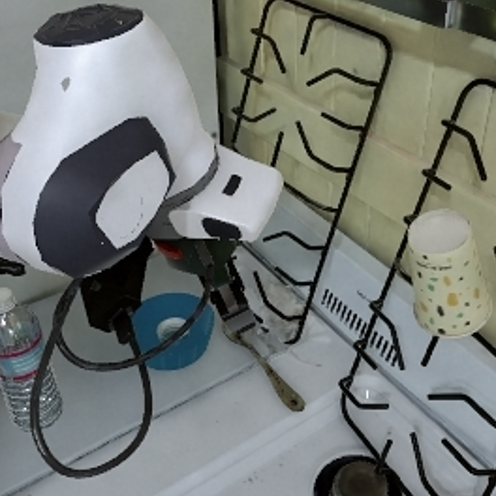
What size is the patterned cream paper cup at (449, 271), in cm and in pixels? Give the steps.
True size ≈ 12.9 cm
Edge pixels: (444, 208), (455, 337)
Size in the image = sqrt((455 - 444)^2 + (337 - 208)^2) = 129 px
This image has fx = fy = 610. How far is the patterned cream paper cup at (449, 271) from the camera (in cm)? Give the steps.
Distance from the camera = focal length * true size / size in the image = 610 * 12.9 / 129 = 61.0 cm
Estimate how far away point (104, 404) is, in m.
0.762
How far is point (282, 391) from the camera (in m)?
0.793
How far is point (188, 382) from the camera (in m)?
0.797
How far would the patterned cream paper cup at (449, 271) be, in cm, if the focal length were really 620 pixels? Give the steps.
Distance from the camera = focal length * true size / size in the image = 620 * 12.9 / 129 = 62.0 cm
